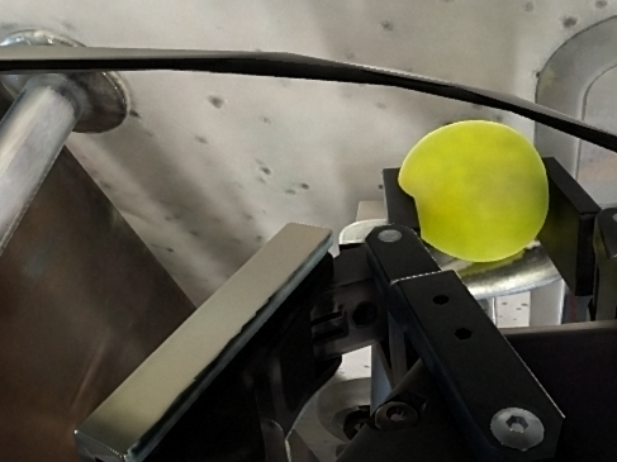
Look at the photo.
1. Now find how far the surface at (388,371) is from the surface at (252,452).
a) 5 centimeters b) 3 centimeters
a
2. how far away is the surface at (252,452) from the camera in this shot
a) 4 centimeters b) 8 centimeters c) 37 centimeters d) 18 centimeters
b
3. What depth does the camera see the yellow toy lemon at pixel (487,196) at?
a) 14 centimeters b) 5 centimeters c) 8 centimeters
a
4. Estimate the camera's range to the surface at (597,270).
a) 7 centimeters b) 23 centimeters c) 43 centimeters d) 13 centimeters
d
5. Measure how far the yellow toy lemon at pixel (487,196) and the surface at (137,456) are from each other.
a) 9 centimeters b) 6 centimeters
a
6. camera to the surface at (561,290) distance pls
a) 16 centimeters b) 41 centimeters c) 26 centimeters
c
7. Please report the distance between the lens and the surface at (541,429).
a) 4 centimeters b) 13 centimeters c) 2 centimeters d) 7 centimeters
d
